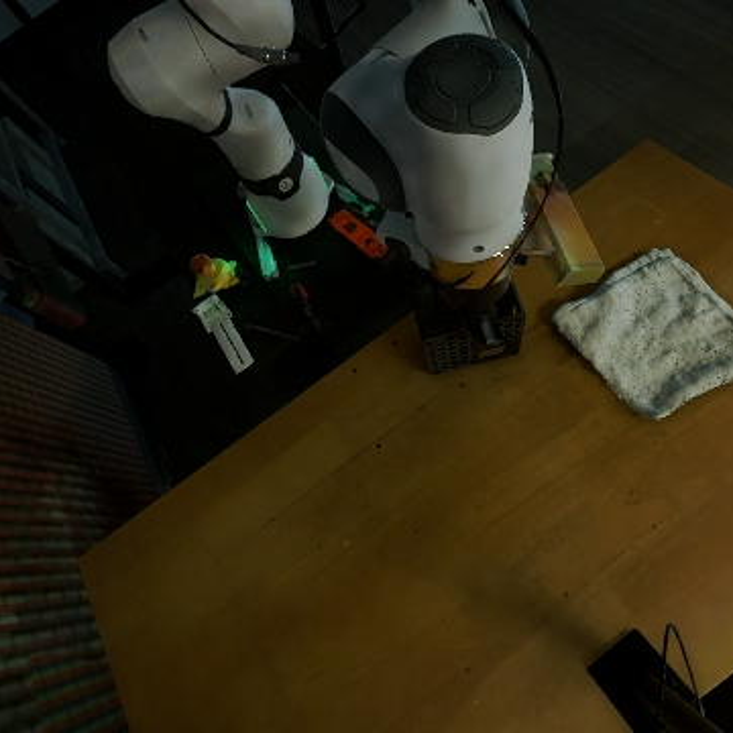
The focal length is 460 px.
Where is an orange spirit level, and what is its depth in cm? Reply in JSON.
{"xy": [383, 257], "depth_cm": 83.7}
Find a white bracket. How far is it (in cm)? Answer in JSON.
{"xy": [206, 310], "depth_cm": 92.8}
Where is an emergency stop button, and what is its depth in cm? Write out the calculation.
Position in the image: (202, 265)
Endpoints: (195, 276), (244, 269)
Size in the image = sqrt((244 - 195)^2 + (276 - 269)^2) = 49 px
Real size: about 9.3 cm
Depth = focal length * real size / size in the image = 460 * 9.3 / 49 = 87.3 cm
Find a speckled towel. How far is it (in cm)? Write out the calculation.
Position in the image: (683, 351)
Endpoints: (612, 275), (712, 386)
Size in the image = sqrt((712 - 612)^2 + (386 - 275)^2) = 149 px
Real size: about 20.0 cm
Depth = focal length * real size / size in the image = 460 * 20.0 / 149 = 61.7 cm
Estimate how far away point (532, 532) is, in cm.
60.4
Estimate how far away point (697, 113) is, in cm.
173.1
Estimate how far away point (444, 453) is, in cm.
66.8
